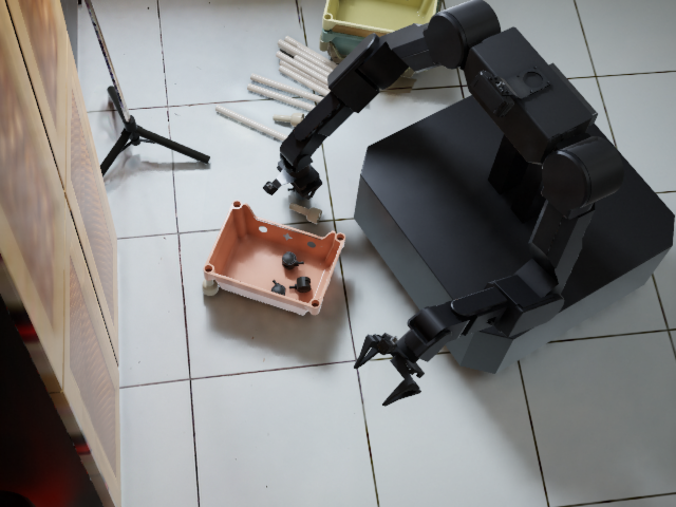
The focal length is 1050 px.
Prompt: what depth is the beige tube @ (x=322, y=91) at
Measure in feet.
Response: 9.7 feet

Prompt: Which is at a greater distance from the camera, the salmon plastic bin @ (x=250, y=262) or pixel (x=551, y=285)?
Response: the salmon plastic bin @ (x=250, y=262)

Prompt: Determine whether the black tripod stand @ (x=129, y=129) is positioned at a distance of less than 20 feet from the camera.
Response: yes

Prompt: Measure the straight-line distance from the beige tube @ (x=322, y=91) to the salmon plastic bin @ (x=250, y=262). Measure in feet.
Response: 1.9 feet

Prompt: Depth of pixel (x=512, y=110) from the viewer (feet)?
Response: 6.8 feet

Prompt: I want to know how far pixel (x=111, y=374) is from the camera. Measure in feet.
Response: 7.6 feet

